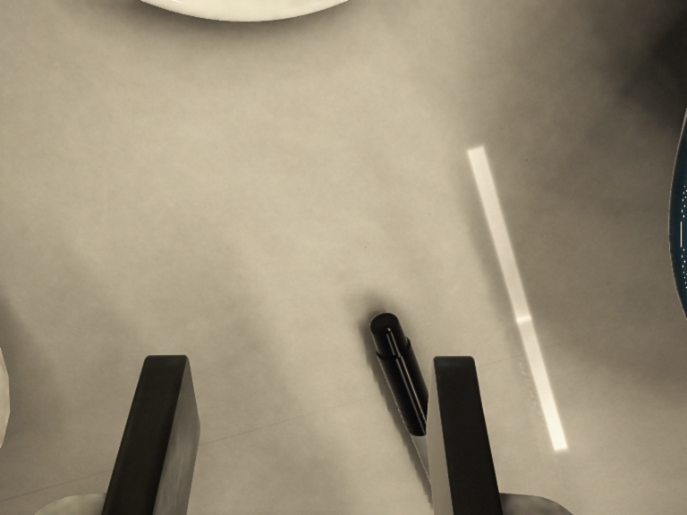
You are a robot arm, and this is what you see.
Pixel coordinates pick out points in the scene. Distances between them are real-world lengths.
Pixel 244,205 lies at a distance from pixel 190,166 of about 2.0 centimeters.
Judging by eye, pixel 190,166 is 22.4 centimeters from the camera.
The depth at pixel 35,469 is 30.0 centimeters.
The distance between the lens and pixel 153,486 is 11.1 centimeters.
The depth of pixel 676,33 is 20.1 centimeters.
Of pixel 479,362 and pixel 263,137, nearest the camera position is pixel 263,137.
The 3D distance between pixel 153,486 and pixel 263,137 comes to 12.7 centimeters.
Pixel 35,469 and pixel 479,362 are 17.6 centimeters apart.
